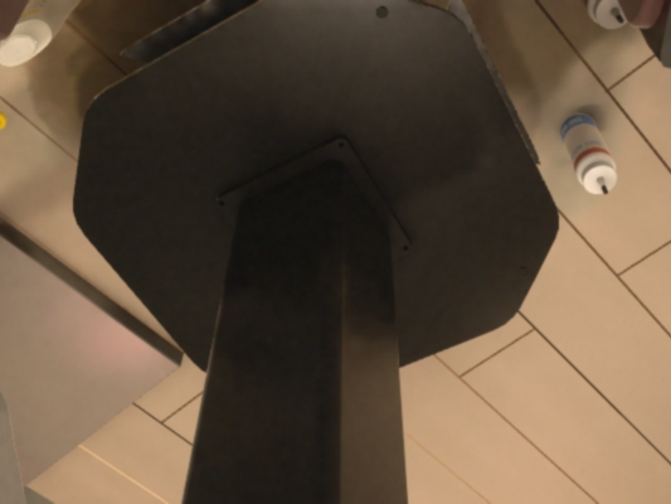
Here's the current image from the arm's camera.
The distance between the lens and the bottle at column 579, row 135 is 122.7 centimeters.
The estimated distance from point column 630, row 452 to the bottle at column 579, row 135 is 72.1 centimeters.
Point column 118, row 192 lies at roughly 106.0 centimeters from the camera.
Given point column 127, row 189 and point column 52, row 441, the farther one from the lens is point column 52, row 441.
